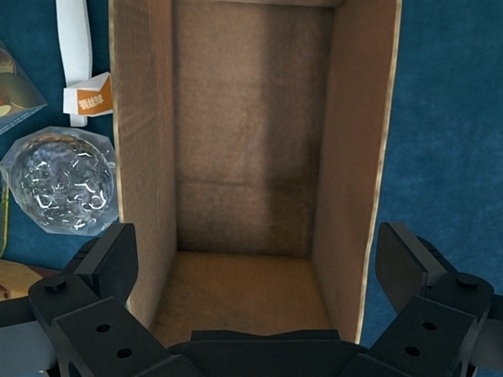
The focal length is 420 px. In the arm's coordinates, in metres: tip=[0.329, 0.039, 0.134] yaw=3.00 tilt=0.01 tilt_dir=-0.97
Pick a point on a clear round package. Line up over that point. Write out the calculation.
Clear round package: at (77, 185)
Going straight down, the gripper lands at: (251, 132)
Error right in the image ≈ -0.137 m
Error up in the image ≈ -0.034 m
Image right, in the arm's axes = (cos(yaw), sin(yaw)) = (cos(3.00), sin(3.00)) = (-0.990, 0.141)
Image up, in the arm's axes = (-sin(yaw), cos(yaw)) = (-0.141, -0.990)
Move = error right * image right + error up * image up = -0.137 * (-0.990, 0.141) + (-0.034) * (-0.141, -0.990) = (0.140, 0.014) m
Target = tip + move = (0.329, 0.039) + (0.140, 0.014) = (0.469, 0.053) m
Distance to move = sqrt(0.140^2 + 0.014^2) = 0.141 m
Lined up before the move (within 0.02 m)? 0.141 >= 0.02, so no
